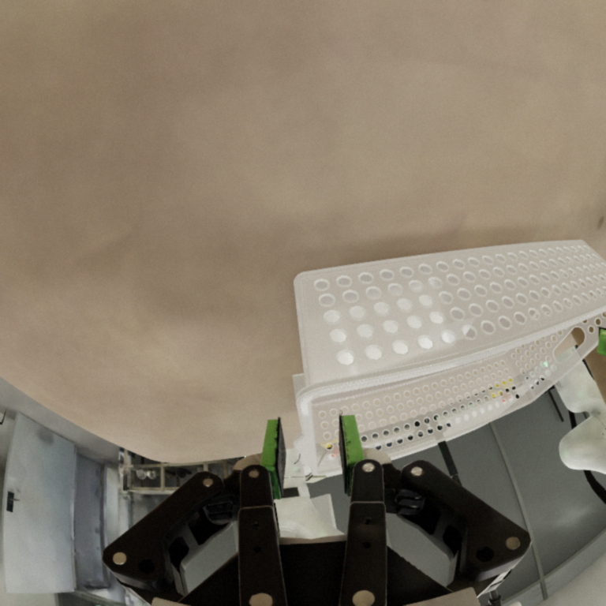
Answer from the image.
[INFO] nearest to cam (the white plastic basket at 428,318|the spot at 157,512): the spot at 157,512
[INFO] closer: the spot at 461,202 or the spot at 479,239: the spot at 461,202
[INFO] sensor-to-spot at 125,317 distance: 16.2 cm
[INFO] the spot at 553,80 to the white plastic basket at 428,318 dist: 15.3 cm
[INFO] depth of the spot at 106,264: 13.1 cm
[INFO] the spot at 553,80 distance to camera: 8.4 cm
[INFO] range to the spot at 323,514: 83.4 cm
